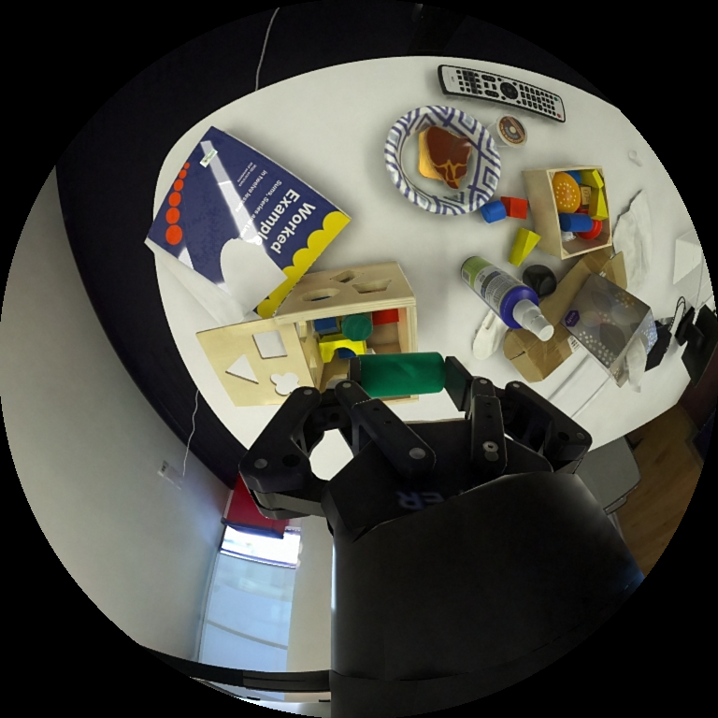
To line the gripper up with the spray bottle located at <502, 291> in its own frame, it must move 5 cm up.
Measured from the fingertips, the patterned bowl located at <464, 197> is 26 cm away.
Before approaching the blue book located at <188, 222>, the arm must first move 26 cm left and 14 cm up.
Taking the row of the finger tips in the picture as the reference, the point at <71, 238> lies above it.
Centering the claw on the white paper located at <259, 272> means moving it 16 cm left and 6 cm up.
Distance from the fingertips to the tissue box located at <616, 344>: 33 cm.
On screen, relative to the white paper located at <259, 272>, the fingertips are lower.
